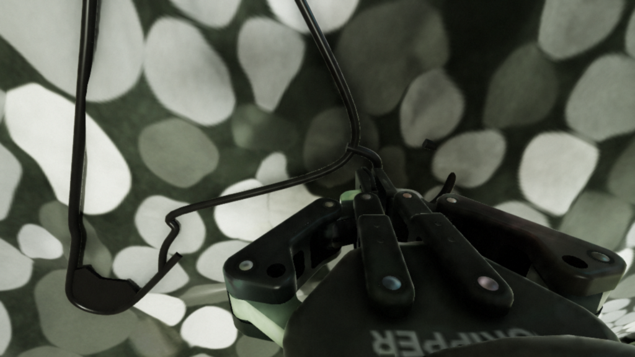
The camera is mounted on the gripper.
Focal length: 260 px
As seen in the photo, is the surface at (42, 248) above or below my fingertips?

below

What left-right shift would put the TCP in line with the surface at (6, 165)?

left 9.2 in

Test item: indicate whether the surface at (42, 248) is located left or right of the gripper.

left

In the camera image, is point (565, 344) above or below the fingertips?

below

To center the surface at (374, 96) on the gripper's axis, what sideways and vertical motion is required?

right 0.1 in / up 2.0 in

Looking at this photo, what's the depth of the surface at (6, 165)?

roughly 6.7 in

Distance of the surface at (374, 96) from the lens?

roughly 6.1 in

